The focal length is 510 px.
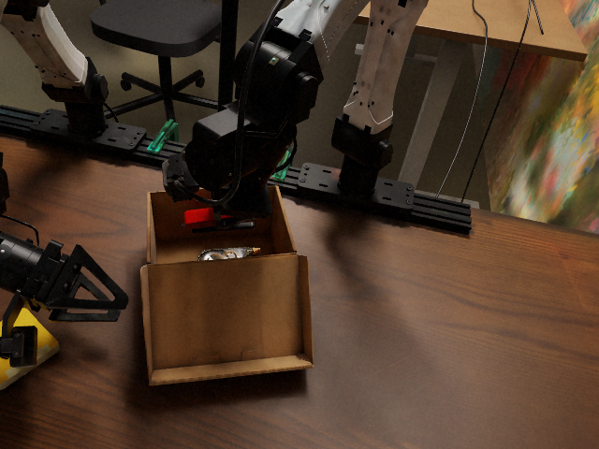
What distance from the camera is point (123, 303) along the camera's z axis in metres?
0.535

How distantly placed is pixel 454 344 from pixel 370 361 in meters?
0.126

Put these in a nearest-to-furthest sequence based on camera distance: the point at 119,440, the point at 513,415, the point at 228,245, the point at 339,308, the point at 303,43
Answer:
the point at 303,43, the point at 119,440, the point at 513,415, the point at 339,308, the point at 228,245

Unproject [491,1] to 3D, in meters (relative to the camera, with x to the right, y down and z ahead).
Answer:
(0.654, -0.760, 1.753)

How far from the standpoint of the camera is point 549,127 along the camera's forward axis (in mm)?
1706

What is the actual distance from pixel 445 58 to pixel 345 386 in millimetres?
1332

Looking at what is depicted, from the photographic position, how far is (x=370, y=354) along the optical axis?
2.231 ft

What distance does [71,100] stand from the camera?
82.4 cm

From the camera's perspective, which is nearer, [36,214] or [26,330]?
[26,330]

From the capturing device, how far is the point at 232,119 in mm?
515

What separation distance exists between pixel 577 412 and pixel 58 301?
2.079 ft

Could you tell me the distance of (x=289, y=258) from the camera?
0.660m

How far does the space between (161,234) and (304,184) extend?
0.840 feet

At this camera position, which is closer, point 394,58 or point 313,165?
point 394,58

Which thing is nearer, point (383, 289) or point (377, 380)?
point (377, 380)

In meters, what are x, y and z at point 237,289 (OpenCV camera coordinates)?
(-0.079, 0.083, 0.641)

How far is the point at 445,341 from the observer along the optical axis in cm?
70.9

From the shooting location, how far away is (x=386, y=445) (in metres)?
0.594

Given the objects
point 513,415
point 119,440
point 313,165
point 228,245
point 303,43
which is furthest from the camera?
point 313,165

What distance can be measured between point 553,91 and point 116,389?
66.98 inches

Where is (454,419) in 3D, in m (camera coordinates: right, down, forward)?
(0.189, 0.239, 0.628)

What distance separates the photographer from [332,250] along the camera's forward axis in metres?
0.809

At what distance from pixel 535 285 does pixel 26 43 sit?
2.687 ft
